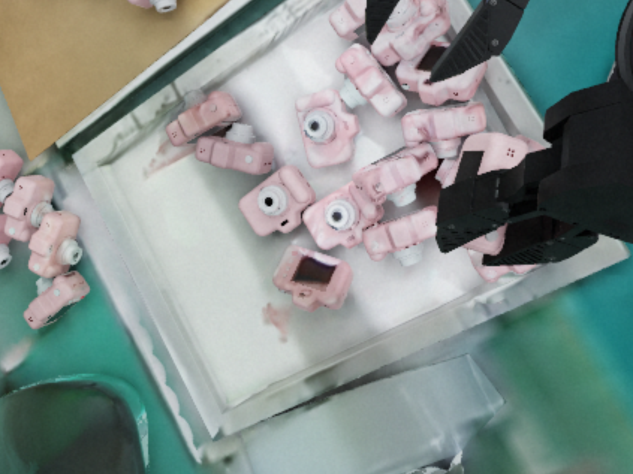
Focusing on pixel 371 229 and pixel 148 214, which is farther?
pixel 148 214

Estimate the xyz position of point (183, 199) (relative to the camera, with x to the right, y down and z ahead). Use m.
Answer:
(-0.164, -0.046, 0.836)

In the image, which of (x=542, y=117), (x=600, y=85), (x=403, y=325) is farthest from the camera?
(x=403, y=325)

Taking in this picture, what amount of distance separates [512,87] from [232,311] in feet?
1.343

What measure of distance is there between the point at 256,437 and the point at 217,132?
37.2cm

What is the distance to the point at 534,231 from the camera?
17.54 inches

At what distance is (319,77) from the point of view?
2.523ft

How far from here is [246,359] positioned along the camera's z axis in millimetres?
845

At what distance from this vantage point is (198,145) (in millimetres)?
766

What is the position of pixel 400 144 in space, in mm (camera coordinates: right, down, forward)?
(91, -102, 757)

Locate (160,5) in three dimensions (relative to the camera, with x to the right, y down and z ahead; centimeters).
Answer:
(-17.6, -26.2, 75.0)

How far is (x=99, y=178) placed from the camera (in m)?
0.841

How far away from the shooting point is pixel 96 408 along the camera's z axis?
0.836 metres

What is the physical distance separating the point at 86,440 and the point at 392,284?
1.394 ft

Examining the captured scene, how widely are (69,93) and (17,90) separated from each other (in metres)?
0.080

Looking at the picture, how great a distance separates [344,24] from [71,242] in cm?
44.0

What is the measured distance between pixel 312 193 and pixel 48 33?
1.310 ft

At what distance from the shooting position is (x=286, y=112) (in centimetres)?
78.5

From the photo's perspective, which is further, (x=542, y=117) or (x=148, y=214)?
(x=148, y=214)

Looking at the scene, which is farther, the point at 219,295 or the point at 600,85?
the point at 219,295

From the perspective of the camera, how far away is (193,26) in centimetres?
78.5

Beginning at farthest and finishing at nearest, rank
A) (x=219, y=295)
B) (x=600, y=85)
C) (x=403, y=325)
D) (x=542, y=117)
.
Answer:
(x=219, y=295), (x=403, y=325), (x=542, y=117), (x=600, y=85)

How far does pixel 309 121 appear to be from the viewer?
729 mm
